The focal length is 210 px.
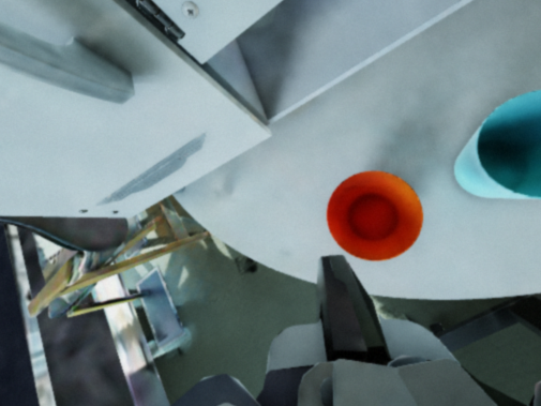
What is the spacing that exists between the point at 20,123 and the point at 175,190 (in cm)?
15.9

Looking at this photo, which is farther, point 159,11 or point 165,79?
point 165,79

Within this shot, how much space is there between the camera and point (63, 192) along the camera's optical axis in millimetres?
232

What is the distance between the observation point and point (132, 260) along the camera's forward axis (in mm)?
998

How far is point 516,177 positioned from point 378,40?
190mm

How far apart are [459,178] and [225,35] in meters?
0.24

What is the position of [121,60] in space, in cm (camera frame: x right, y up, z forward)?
(-8.2, 8.0, 12.9)

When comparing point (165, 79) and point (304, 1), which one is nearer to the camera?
point (165, 79)

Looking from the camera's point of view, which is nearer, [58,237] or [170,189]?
[170,189]

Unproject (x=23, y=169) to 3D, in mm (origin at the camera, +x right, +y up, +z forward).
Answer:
(-190, 26, 187)

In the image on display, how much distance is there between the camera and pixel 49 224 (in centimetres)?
69.5

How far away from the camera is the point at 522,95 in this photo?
0.441 ft

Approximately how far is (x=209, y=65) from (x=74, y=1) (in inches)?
2.83

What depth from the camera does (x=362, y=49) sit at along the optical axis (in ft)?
0.65

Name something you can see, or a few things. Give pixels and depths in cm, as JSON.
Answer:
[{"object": "orange cup", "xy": [361, 212], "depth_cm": 25.3}]

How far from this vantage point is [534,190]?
16.0cm

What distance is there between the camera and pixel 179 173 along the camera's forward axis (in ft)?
0.87

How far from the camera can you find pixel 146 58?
131 mm
